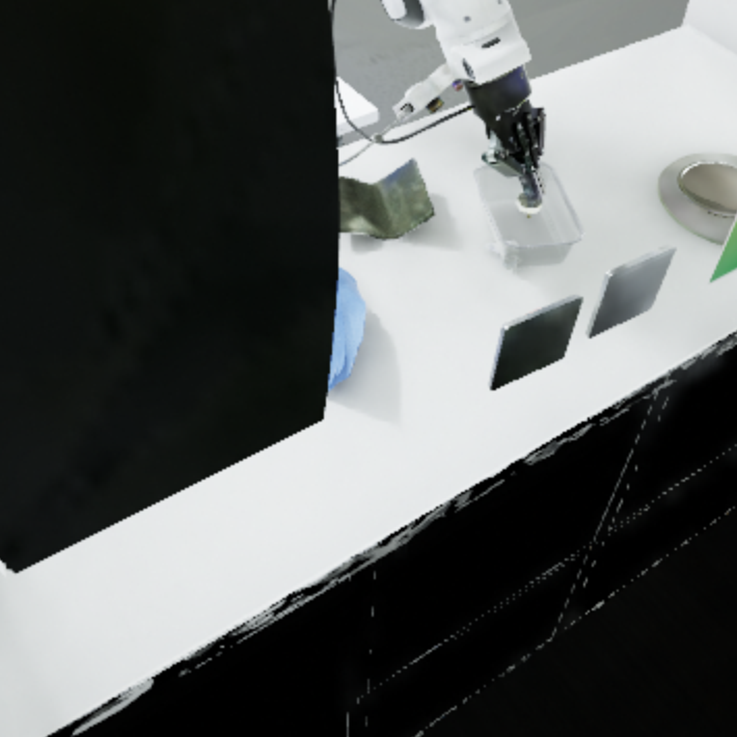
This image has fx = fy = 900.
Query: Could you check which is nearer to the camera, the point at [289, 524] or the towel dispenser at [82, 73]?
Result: The towel dispenser at [82, 73]
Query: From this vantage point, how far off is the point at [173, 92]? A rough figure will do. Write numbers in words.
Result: Seventeen inches
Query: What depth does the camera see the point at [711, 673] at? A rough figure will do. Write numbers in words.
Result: Sixty-eight inches
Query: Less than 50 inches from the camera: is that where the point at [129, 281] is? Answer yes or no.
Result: Yes
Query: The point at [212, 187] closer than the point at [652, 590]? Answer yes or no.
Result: Yes
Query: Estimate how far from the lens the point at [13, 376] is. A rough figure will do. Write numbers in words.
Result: Nineteen inches
